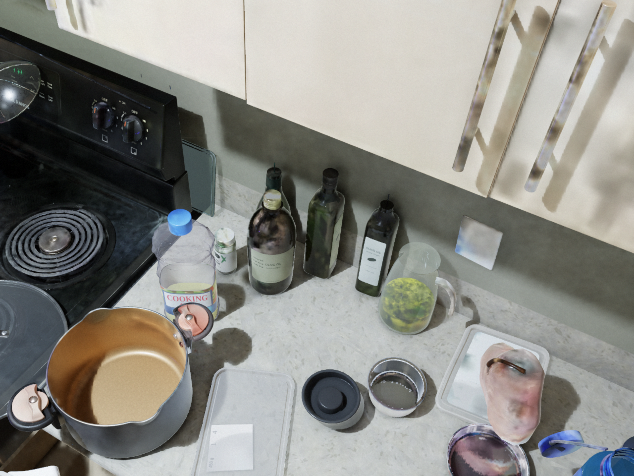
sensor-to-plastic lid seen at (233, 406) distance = 1139 millimeters
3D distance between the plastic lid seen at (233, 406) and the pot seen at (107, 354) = 261 millimeters
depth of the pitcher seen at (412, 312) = 1212 millimeters
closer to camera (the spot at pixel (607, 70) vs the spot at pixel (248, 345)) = The spot at pixel (607, 70)
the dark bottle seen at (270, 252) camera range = 1210 millimeters
